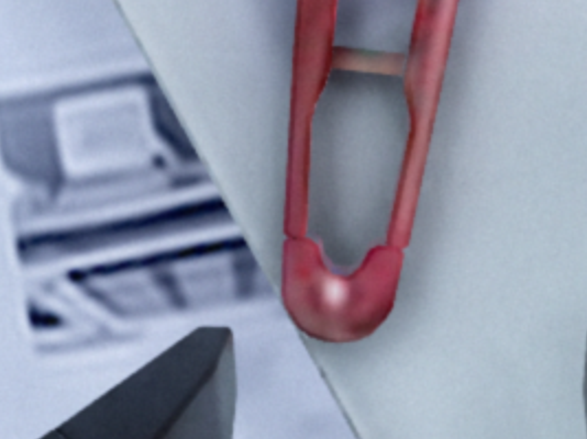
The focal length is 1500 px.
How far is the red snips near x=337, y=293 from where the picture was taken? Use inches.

7.7

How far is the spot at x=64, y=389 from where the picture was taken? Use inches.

14.8

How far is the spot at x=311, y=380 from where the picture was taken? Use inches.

14.7

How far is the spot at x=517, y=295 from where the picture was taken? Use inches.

8.2

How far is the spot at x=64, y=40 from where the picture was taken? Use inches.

14.4

